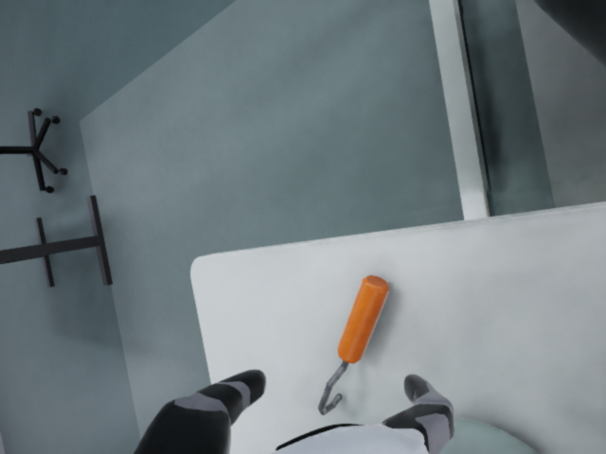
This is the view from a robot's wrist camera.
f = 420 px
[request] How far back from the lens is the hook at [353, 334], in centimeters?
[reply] 35.3 centimeters
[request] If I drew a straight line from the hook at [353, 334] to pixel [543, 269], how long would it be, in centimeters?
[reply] 15.2 centimeters
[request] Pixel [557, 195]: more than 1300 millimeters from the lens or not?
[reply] no
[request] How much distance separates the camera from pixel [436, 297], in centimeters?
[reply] 32.4 centimeters
